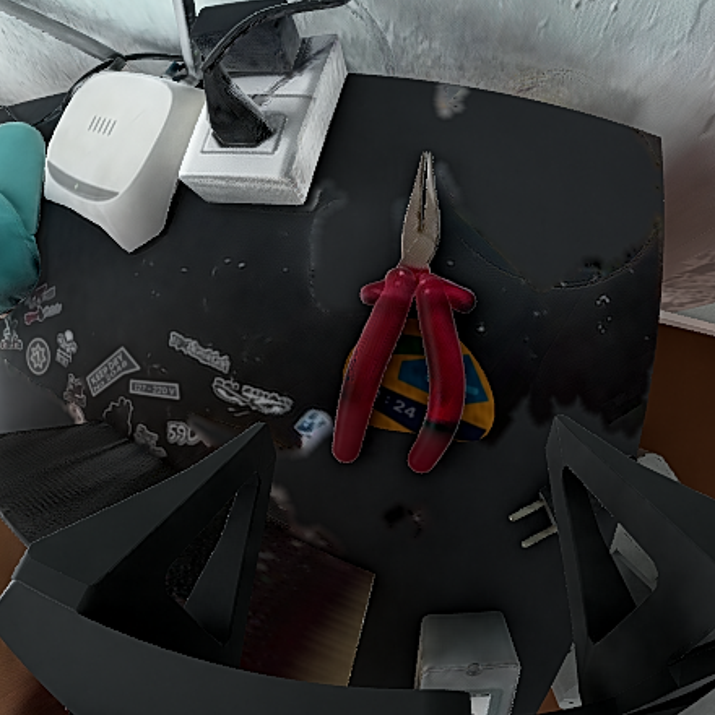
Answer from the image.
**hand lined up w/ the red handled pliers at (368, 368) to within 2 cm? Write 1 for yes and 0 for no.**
0

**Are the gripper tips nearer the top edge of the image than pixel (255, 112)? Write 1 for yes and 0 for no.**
0

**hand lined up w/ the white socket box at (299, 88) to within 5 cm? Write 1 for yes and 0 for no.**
0

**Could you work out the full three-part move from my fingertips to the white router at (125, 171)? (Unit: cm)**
left 18.9 cm; up 6.6 cm; forward 15.1 cm

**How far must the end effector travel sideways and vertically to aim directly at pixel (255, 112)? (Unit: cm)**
left 7.7 cm; up 9.0 cm

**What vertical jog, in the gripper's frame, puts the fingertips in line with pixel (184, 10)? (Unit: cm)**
up 15.9 cm

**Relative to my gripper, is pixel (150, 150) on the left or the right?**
left

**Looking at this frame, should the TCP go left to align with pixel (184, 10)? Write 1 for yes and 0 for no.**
1

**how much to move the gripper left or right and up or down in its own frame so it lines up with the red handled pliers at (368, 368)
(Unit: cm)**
left 2.1 cm; down 3.5 cm

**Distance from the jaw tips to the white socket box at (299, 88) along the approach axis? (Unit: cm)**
15.1 cm

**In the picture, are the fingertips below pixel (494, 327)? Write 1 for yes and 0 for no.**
1

